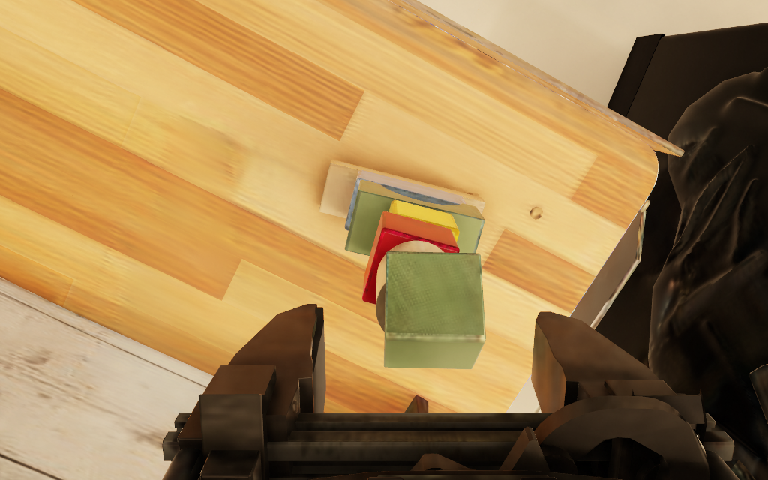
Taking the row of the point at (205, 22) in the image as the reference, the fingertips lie below it.
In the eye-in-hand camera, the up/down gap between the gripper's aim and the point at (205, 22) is 9.0 centimetres up.
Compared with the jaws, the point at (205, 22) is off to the left.
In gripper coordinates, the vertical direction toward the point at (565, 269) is down.
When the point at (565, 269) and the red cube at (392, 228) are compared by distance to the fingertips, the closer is the red cube at (392, 228).
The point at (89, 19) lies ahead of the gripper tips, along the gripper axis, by 20.4 centimetres.
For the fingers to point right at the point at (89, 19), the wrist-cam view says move up.
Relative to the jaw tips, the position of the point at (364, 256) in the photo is higher.
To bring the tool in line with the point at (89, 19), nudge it left.
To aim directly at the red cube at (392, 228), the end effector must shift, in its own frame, up.
